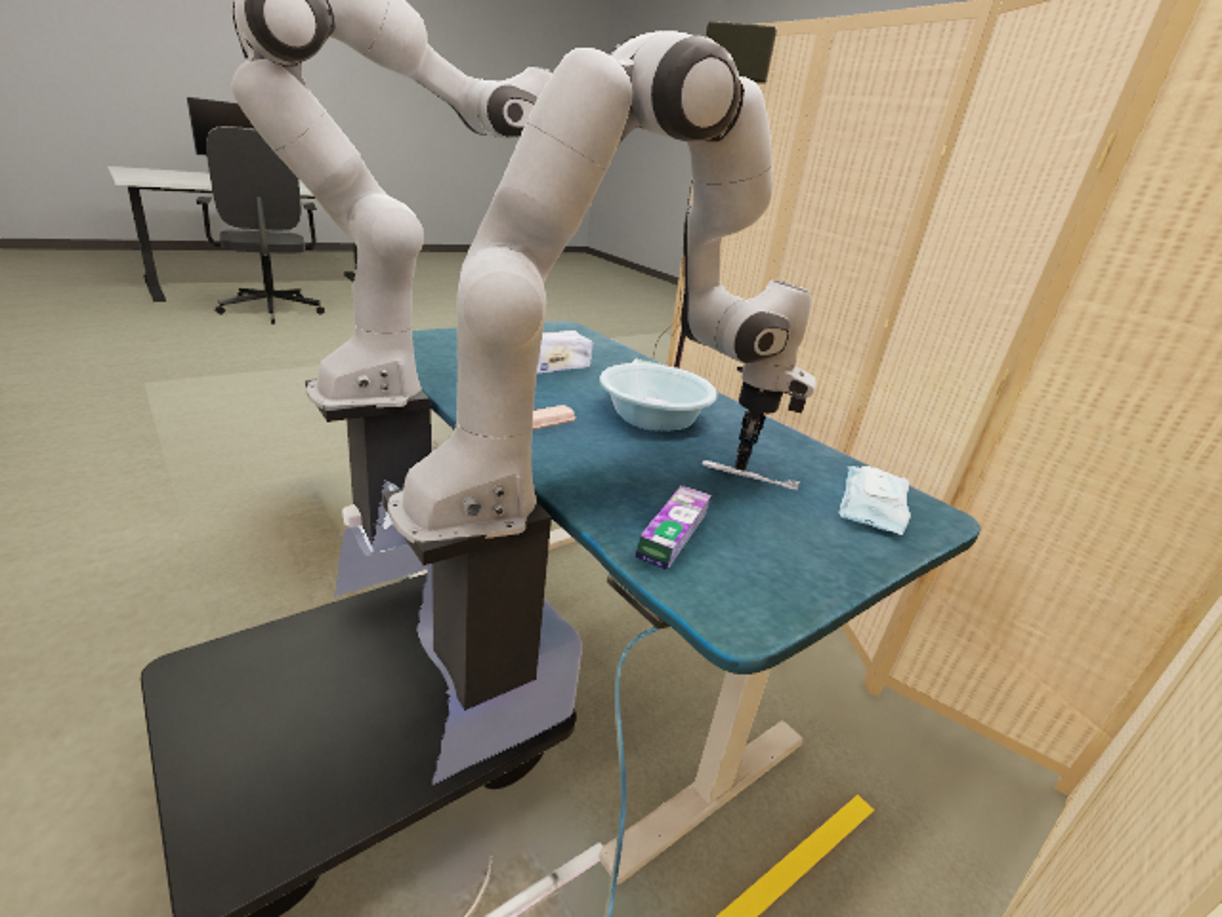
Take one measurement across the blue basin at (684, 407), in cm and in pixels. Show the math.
True size ~ 21.9 cm
Opposite edges: (609, 392), (711, 403)
Size in the image = sqrt((711 - 609)**2 + (403 - 392)**2) = 103 px
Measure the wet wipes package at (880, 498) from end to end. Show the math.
True size ~ 10.6 cm
Opposite edges: (845, 489), (906, 506)
Size in the image = sqrt((906 - 845)**2 + (506 - 489)**2) = 63 px
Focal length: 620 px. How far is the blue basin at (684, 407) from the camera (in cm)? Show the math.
Depth = focal length * true size / size in the image = 620 * 21.9 / 103 = 131.8 cm
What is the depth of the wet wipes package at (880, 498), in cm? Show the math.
Depth = focal length * true size / size in the image = 620 * 10.6 / 63 = 104.3 cm
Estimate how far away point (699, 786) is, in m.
1.368
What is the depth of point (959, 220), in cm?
150.8
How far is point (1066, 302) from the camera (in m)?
1.221
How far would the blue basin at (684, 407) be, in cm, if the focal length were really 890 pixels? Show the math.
Depth = focal length * true size / size in the image = 890 * 21.9 / 103 = 189.2 cm
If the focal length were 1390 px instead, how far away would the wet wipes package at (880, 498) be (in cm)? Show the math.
Depth = focal length * true size / size in the image = 1390 * 10.6 / 63 = 233.9 cm
